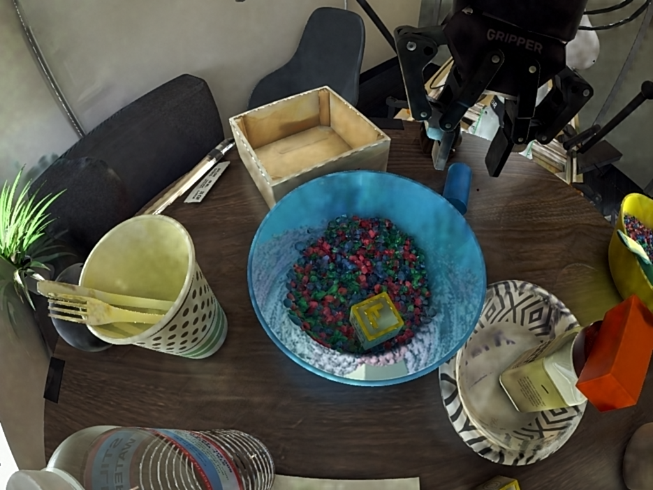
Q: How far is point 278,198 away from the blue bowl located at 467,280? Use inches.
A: about 7.0 in
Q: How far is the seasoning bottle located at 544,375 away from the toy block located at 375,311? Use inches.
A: about 5.2 in
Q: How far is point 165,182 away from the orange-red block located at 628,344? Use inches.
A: about 57.3 in
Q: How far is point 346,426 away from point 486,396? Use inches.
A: about 4.7 in
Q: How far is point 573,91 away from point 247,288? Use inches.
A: about 12.0 in
